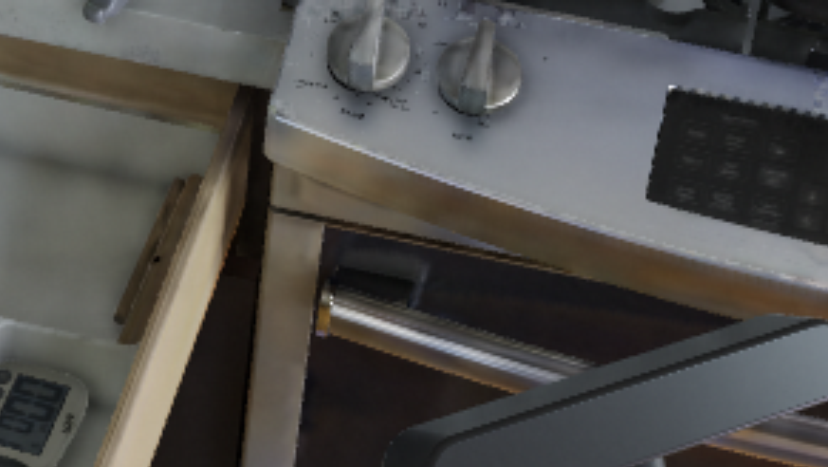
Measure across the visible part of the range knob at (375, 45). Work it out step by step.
Real span ≈ 5.2 cm
Endpoints: (332, 76), (401, 28)
Span in the image = sqrt((401 - 332)^2 + (76 - 28)^2) = 84 px
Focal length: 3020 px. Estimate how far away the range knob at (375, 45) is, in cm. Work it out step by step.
Depth = focal length * real span / span in the image = 3020 * 5.2 / 84 = 187.0 cm
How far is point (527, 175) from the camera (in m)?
1.81
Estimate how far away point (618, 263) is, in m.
1.80
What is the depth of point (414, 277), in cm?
192.7
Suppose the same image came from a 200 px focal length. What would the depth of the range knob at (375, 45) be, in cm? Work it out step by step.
Depth = focal length * real span / span in the image = 200 * 5.2 / 84 = 12.4 cm
